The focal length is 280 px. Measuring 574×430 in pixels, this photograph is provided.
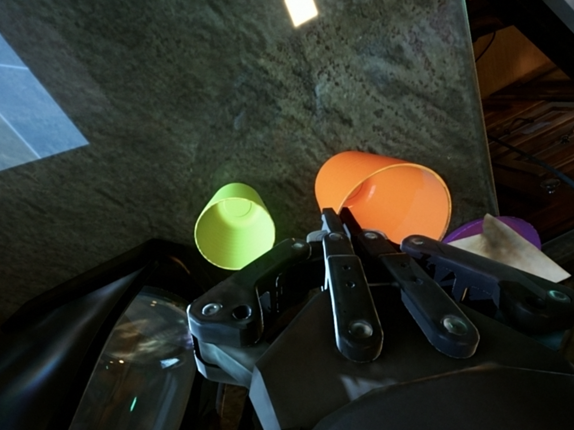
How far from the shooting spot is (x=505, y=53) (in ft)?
3.979

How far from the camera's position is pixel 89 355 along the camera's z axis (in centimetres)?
19.3

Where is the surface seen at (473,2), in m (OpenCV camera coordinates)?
(0.418, -0.475, 0.623)

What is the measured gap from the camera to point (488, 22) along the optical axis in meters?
0.611

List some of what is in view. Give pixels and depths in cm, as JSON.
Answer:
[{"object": "yellow-green cup", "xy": [249, 221], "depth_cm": 34.8}, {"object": "blue cable", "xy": [571, 184], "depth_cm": 52.0}]

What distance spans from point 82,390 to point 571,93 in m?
1.327

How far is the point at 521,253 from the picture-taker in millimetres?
423

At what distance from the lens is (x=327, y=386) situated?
2.61 inches

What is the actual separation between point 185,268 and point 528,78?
147.1 centimetres

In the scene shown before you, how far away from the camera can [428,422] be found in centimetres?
3.7

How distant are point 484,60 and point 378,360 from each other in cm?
158.0

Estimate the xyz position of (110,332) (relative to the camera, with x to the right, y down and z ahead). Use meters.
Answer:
(-0.140, 0.094, 0.221)

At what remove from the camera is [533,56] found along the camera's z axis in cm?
123.5

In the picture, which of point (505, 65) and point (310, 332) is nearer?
point (310, 332)

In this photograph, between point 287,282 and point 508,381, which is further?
point 287,282

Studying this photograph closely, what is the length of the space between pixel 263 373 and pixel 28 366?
0.844 feet

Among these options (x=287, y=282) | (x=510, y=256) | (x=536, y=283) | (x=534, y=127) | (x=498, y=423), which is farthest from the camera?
(x=534, y=127)

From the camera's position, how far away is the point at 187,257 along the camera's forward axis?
0.333 meters
